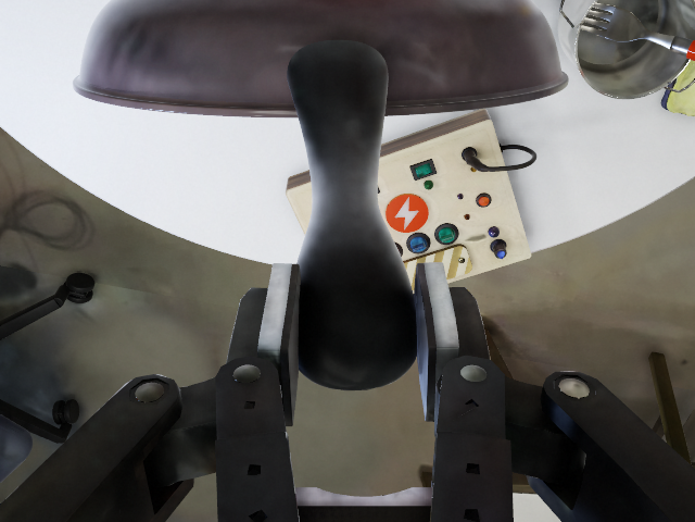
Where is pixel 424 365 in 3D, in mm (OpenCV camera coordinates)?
(17, 23, 164)

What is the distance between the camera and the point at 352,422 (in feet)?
6.07

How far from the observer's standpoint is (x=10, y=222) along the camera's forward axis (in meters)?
1.55

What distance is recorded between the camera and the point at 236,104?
345 millimetres

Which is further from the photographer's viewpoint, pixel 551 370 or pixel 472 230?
pixel 551 370

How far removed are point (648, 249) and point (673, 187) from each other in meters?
0.95

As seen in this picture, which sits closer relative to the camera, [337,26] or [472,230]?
[337,26]

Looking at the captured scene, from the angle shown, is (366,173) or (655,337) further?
(655,337)

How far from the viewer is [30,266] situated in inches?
63.45

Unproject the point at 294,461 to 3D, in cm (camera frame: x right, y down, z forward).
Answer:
(-13.8, 52.7, 192.4)

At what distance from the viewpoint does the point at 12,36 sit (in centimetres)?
62.5

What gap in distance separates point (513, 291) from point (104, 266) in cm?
90.8

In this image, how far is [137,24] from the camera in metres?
0.37

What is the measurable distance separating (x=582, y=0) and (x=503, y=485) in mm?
535

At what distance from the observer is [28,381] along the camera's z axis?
178.3 centimetres

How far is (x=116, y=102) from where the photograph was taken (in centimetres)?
37.3

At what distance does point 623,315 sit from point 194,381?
3.357 feet

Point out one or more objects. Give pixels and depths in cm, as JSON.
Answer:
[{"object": "red-handled utensil", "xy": [619, 19], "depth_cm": 59.1}, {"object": "office chair", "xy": [12, 445], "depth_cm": 132.3}]
